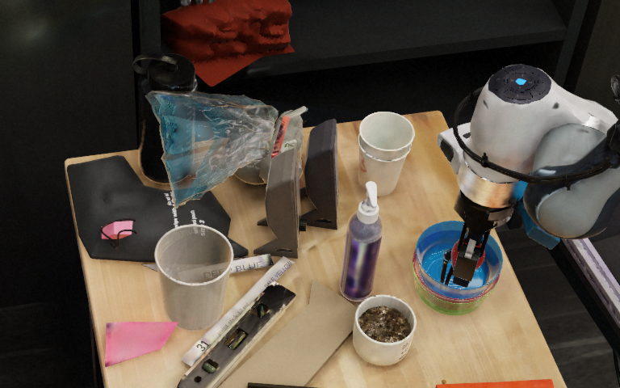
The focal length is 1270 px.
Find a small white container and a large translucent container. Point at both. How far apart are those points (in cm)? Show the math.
Small white container: pixel (383, 355), depth ≈ 165.5 cm
Large translucent container: pixel (194, 253), depth ≈ 169.6 cm
Offset in the image plane ≈ 28.2 cm
Depth offset = 169.6 - 165.5 = 4.1 cm
Total distance = √(offset in the image plane² + depth offset²) = √(28.2² + 4.1²) = 28.5 cm
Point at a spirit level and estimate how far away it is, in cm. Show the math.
Pixel: (219, 352)
Opposite edges: (225, 330), (248, 352)
Span in pixels = √((248 - 225)² + (352 - 330)²) = 32 px
Actual span ≈ 4.2 cm
Distance from the camera = focal length · actual span / span in pixels = 1270 · 4.2 / 32 = 166.7 cm
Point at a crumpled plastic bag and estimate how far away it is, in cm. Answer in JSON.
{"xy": [250, 138], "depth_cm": 171.7}
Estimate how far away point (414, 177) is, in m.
1.91
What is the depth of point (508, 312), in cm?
175.7
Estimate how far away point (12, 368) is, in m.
2.79
